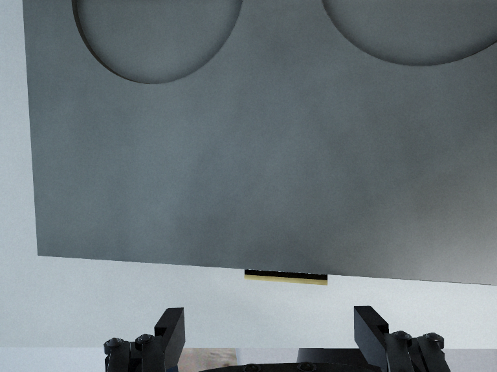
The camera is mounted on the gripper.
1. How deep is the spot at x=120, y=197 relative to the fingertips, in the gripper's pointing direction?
Roughly 15 mm ahead of the tips.
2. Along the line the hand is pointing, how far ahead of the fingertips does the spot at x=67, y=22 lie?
Around 17 mm to go.
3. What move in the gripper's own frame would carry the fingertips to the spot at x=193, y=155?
That's 32 mm left, 72 mm up and 6 mm forward.
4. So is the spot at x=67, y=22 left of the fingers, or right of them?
The spot at x=67, y=22? left.
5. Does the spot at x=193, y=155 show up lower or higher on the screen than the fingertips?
The spot at x=193, y=155 is higher in the picture.
